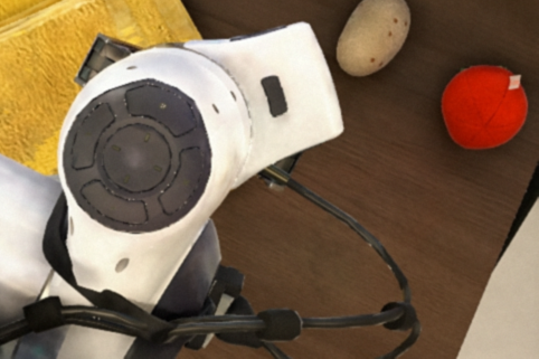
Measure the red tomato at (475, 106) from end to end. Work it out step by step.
Physical size: about 5.4 cm
Opposite edges: (441, 106), (527, 106)
Size in pixels = 527 - 441 = 86 px
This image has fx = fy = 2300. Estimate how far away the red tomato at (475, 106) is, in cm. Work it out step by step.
Depth = focal length * physical size / size in pixels = 2300 * 5.4 / 86 = 144.4 cm
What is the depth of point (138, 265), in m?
1.077
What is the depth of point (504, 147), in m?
1.492
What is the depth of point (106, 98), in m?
1.062
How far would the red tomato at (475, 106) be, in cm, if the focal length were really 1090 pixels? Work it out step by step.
Depth = focal length * physical size / size in pixels = 1090 * 5.4 / 86 = 68.4 cm
